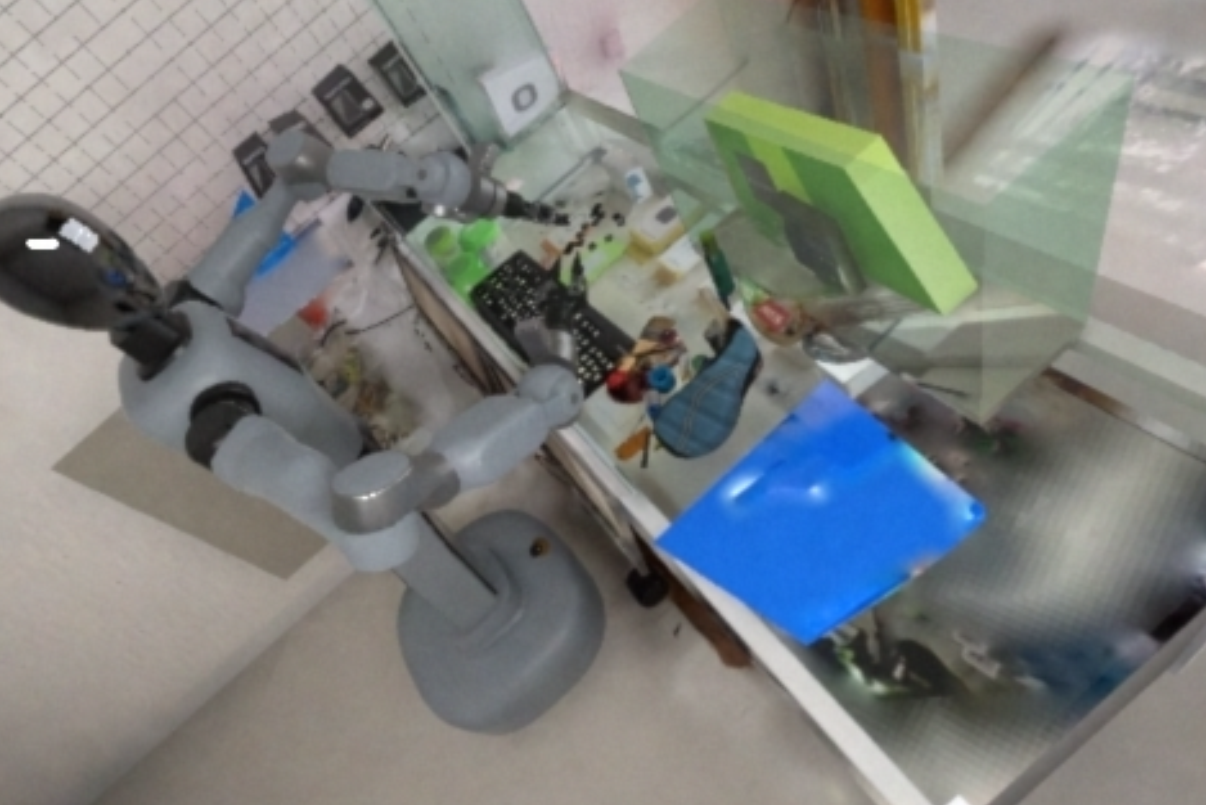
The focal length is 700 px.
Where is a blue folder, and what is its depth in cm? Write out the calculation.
Pixel: (767, 525)
Edge pixels: (742, 601), (910, 445)
Size in the image = √((910 − 742)² + (601 − 445)²) = 229 px
Physical size ≈ 29.9 cm
Depth = focal length × physical size ÷ size in the image = 700 × 29.9 ÷ 229 = 91.4 cm
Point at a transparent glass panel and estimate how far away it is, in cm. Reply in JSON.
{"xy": [441, 32], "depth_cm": 153.7}
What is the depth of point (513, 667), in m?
1.774
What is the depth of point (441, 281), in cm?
159.3
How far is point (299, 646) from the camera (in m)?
2.491
